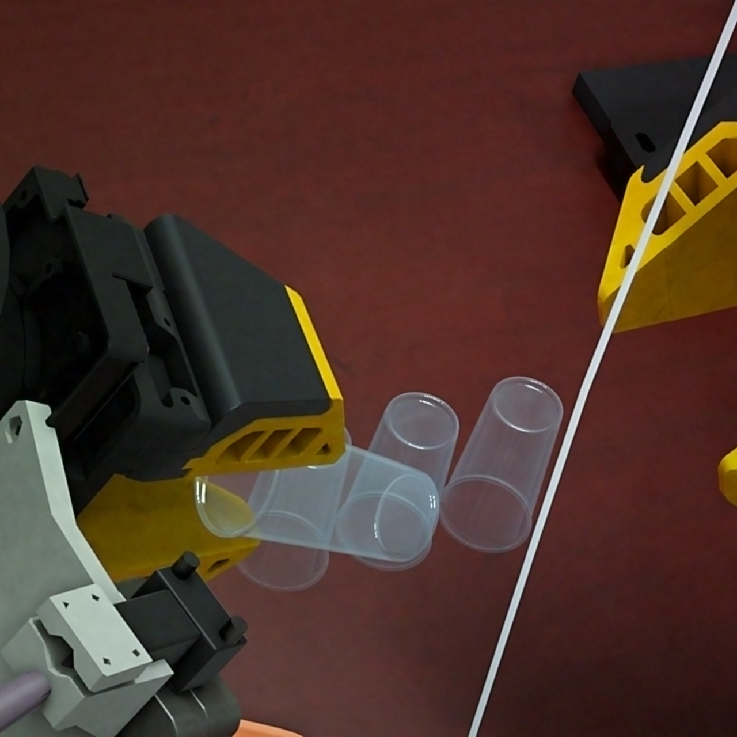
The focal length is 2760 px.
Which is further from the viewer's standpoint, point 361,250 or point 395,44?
point 395,44

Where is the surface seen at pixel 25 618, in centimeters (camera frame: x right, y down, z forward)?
(-7.0, 5.1, 56.0)

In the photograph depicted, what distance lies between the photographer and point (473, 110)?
3.407ft

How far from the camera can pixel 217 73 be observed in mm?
1021

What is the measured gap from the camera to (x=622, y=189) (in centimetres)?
102.7

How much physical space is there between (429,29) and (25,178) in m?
0.486

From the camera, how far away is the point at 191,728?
55.6 centimetres

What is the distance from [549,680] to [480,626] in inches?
1.10

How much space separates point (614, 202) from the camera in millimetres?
1021

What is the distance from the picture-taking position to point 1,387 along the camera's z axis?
577mm

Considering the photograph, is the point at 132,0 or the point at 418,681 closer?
the point at 418,681

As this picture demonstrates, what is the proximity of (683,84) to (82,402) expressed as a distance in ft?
1.760

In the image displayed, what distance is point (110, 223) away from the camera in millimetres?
590

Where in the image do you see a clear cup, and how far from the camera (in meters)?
(502, 432), 0.858 meters

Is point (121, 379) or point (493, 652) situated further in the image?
point (493, 652)

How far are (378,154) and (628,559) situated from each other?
19.5 centimetres

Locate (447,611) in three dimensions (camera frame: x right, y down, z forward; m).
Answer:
(0.025, 0.076, 0.871)

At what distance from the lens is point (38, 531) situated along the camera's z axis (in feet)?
1.825
